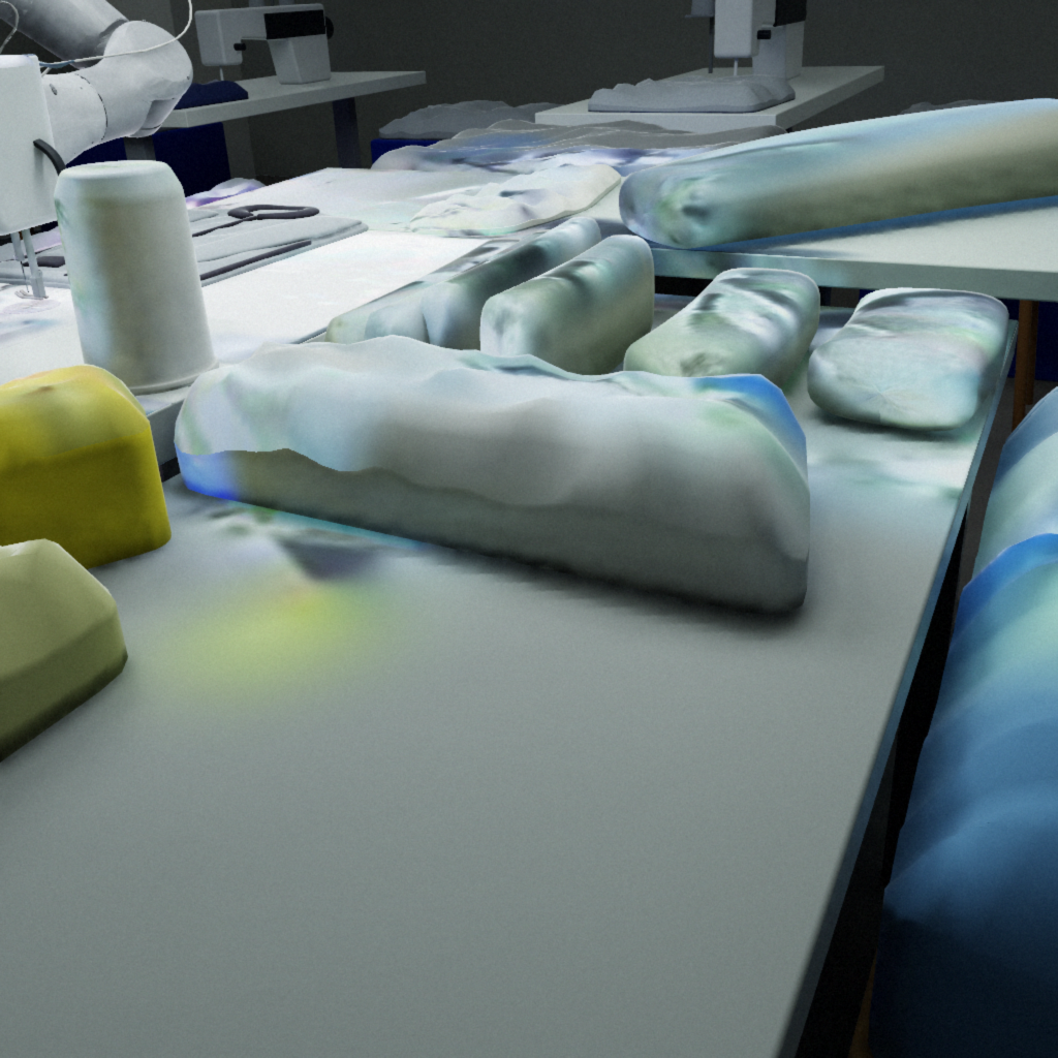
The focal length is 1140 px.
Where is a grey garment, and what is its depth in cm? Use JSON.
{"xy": [214, 237], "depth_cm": 129.4}
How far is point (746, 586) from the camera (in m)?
0.604
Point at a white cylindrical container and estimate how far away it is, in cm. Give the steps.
Pixel: (121, 318)
Edge pixels: (109, 161), (158, 393)
Size in pixels = √((158 − 109)² + (393 − 161)²) = 237 px
True size ≈ 16.4 cm
Distance from the camera = focal length × true size / size in pixels = 1140 × 16.4 / 237 = 78.9 cm
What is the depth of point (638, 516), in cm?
61.9
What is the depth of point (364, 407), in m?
0.714
